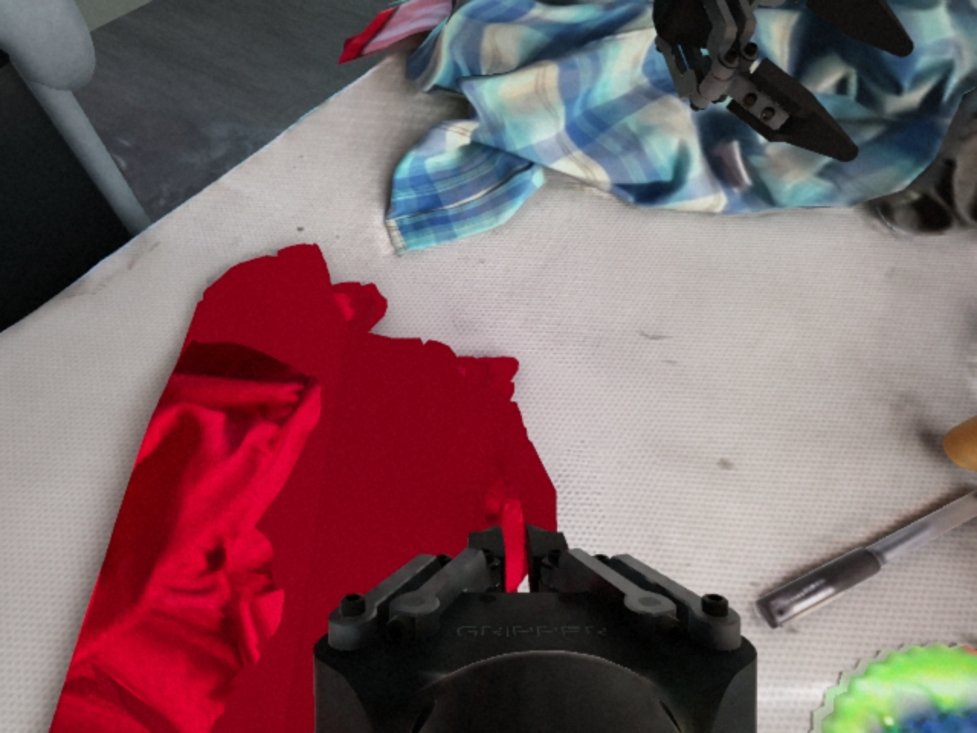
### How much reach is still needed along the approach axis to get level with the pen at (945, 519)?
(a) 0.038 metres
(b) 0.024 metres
a

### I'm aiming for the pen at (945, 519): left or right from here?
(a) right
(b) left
a

